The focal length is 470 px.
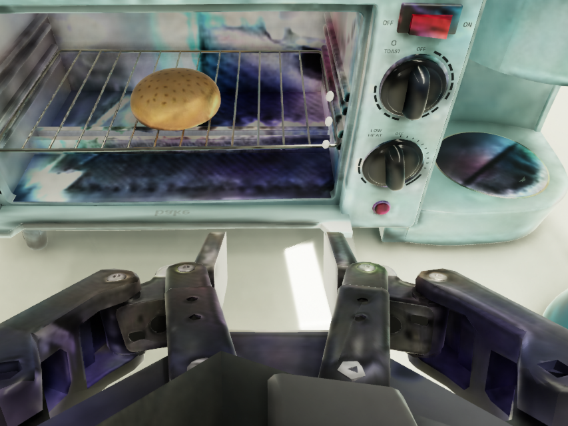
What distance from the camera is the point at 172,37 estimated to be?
41.5 centimetres

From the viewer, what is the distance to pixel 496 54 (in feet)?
0.94

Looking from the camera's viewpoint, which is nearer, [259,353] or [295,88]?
[259,353]

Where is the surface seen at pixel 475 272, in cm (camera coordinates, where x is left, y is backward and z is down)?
(-14.5, -35.8, 4.5)

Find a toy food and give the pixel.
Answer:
(186, 94)

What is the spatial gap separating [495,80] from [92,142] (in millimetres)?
338

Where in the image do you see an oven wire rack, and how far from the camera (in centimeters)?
[195,51], 41.9 centimeters

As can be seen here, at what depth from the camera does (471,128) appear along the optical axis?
423 millimetres

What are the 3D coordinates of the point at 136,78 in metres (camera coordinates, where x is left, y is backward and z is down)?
(0.140, -0.441, -0.127)

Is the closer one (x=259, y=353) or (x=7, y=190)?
(x=259, y=353)

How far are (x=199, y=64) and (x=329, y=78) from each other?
0.13m

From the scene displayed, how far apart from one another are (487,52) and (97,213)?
0.28m

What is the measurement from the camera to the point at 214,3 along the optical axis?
0.24 m

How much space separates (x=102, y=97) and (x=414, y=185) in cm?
30.1

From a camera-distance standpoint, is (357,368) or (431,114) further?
(431,114)

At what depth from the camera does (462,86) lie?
16.12 inches

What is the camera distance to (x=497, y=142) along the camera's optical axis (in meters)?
0.41

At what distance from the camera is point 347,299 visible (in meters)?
0.10

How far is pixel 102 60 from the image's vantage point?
428 mm
